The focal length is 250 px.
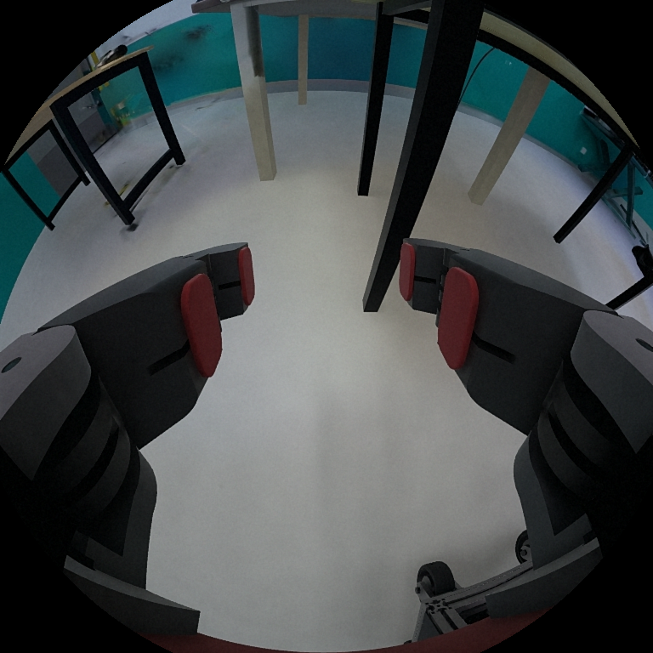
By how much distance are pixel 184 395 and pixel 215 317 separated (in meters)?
0.035

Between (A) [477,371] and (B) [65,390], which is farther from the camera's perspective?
(A) [477,371]

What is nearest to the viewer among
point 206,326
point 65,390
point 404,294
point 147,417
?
point 65,390

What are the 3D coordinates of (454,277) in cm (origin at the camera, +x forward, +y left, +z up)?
(7.9, -4.5, 1.7)

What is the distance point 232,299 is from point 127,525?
120mm

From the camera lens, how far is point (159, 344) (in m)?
0.057

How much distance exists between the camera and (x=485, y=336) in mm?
62

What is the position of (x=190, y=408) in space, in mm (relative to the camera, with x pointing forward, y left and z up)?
(69, 43, -26)

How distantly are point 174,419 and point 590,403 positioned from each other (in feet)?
0.346

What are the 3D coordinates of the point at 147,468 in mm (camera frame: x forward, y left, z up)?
(43, 44, -35)

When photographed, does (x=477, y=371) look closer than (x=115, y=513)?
No

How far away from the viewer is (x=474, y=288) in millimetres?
65

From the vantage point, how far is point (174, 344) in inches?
2.40

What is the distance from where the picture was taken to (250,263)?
5.91 inches

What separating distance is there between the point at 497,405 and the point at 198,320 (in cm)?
9.8

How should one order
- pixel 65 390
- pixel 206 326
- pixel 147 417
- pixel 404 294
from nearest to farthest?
pixel 65 390, pixel 147 417, pixel 206 326, pixel 404 294

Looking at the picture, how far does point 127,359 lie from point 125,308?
0.013 meters

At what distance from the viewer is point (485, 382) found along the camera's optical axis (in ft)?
0.211

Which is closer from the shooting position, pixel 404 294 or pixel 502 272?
pixel 502 272

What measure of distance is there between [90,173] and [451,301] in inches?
48.05

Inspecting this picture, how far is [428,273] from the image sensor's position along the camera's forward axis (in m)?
0.126

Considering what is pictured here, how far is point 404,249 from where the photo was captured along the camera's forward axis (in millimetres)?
144

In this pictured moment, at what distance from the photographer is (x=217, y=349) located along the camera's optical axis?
3.52 inches
